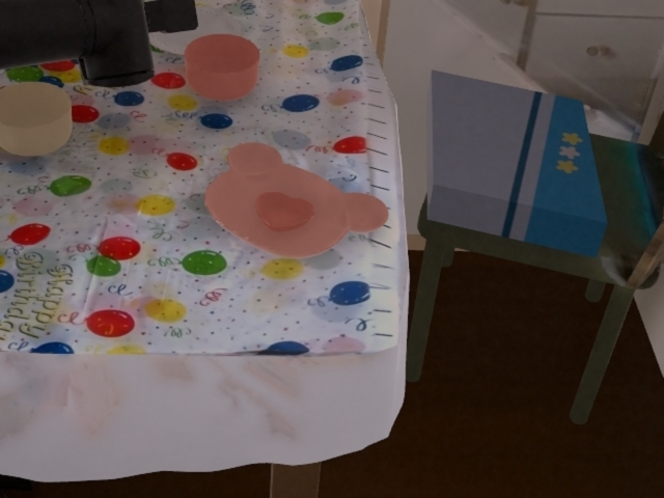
Question: does the point at 219,14 exceed 3 meters in distance from the camera
A. No
B. Yes
Answer: A. No

Question: does the heart-shaped dish near 282,218 exceed 0.5 meters in distance from the camera
A. Yes
B. No
Answer: A. Yes

Question: does the pink plate near 228,206 exceed 2.9 meters in distance from the camera
A. No
B. Yes
Answer: A. No

Question: does the point at 211,188 exceed 3 meters in distance from the camera
A. No
B. Yes
Answer: A. No

Question: does the cream bowl near 32,129 exceed 3 meters in distance from the camera
A. Yes
B. No
Answer: B. No

Question: does the pink bowl near 238,64 exceed 3.2 meters in distance from the camera
A. Yes
B. No
Answer: B. No

